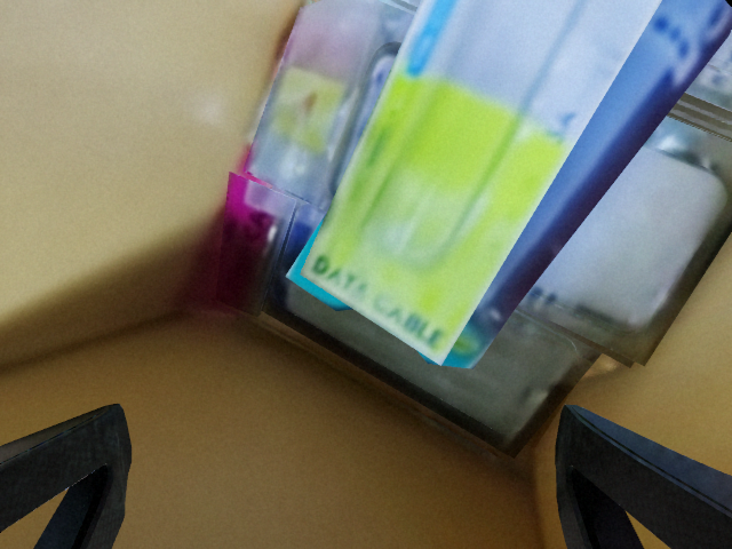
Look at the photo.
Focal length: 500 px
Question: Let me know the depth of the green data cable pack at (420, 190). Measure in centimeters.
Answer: 21.5

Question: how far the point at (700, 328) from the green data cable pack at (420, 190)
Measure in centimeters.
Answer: 13.7

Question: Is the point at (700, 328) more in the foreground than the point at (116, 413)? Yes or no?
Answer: no

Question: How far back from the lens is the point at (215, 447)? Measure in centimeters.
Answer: 20.1

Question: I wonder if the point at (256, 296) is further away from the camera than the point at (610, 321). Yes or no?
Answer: yes

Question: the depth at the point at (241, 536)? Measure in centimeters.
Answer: 16.7

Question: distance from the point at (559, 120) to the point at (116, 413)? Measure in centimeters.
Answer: 17.7

